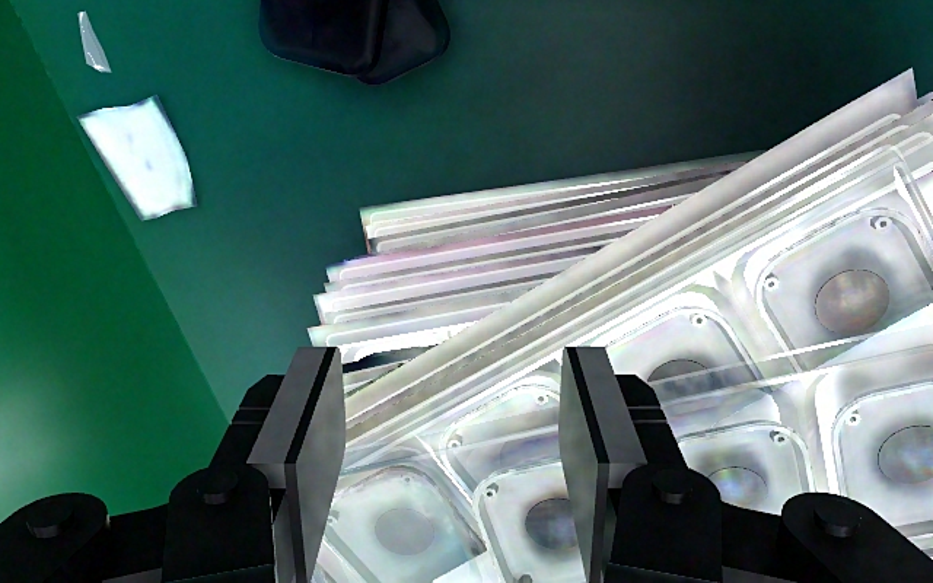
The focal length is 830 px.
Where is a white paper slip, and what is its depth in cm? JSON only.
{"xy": [152, 190], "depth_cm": 33.9}
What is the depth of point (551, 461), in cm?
19.0
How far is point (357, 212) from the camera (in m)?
0.345
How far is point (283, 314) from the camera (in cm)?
36.4
